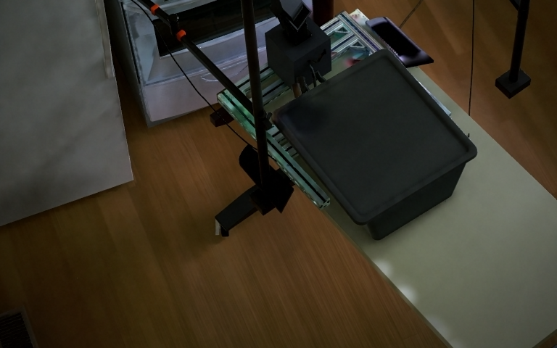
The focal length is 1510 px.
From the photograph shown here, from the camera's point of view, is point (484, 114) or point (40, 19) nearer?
point (40, 19)

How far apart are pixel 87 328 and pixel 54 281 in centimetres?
21.8

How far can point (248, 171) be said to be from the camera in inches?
176.35

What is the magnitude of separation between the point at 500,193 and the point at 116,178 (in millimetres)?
1486

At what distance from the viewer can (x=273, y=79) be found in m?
4.669

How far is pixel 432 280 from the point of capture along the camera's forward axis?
4.276m

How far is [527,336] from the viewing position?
4.172m

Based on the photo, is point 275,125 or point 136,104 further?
point 136,104

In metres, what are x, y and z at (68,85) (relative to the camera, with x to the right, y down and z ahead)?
(-0.662, -0.278, 4.756)

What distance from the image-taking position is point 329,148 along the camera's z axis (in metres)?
4.313

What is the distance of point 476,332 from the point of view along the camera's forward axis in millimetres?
4185

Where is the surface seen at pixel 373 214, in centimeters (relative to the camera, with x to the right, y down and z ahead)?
(26.3, 11.2, 418.5)

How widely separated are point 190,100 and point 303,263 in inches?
27.83

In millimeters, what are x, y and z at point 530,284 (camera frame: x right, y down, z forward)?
(711, 312, 4255)

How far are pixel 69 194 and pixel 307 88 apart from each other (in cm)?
114.5

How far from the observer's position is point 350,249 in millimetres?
5177

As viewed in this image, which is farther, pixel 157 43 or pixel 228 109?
pixel 157 43

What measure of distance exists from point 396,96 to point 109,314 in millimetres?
1342

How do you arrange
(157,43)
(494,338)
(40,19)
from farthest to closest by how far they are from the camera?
(157,43), (40,19), (494,338)

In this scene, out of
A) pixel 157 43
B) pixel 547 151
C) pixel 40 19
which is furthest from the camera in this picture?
pixel 547 151

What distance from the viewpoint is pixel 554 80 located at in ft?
18.053

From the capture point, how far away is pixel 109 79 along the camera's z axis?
481.1 centimetres

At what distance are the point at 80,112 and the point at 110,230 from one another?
542mm
